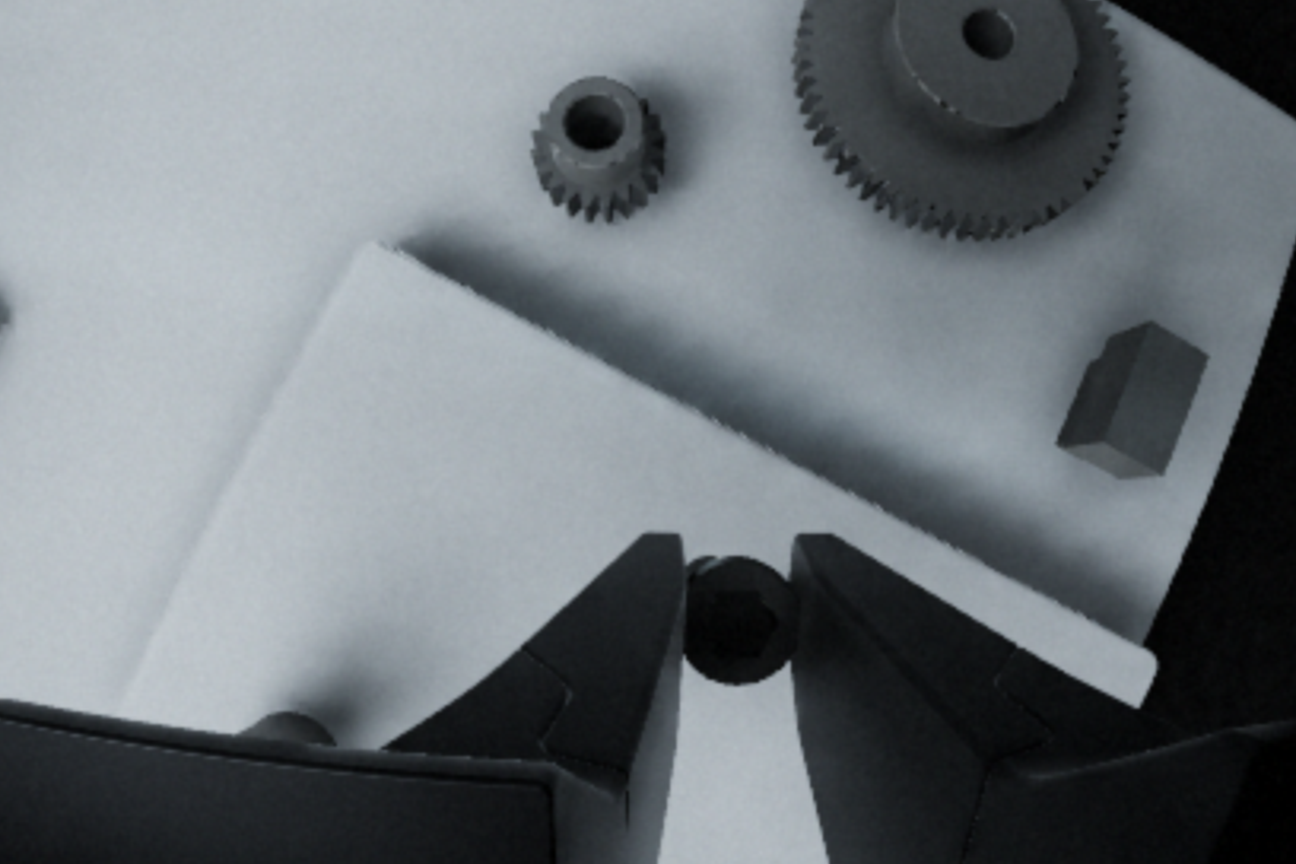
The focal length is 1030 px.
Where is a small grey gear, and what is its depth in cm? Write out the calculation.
Position in the image: (640, 157)
Edge pixels: (537, 170), (660, 129)
Size in the image = √((660 - 537)² + (170 - 129)²) = 130 px
Actual size ≈ 2.1 cm
Distance from the camera = focal length · actual size / size in the image = 1030 · 2.1 / 130 = 16.6 cm
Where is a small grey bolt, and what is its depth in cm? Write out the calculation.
Position in the image: (757, 646)
Edge pixels: (741, 555), (741, 686)
Size in the image = 686 - 555 = 131 px
Actual size ≈ 1.3 cm
Distance from the camera = focal length · actual size / size in the image = 1030 · 1.3 / 131 = 10.2 cm
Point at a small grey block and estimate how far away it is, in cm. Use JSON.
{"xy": [1129, 433], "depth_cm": 14.0}
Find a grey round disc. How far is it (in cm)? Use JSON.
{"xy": [986, 52], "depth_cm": 17.0}
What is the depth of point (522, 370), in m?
0.160
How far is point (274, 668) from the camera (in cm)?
15.4
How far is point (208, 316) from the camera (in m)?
0.178
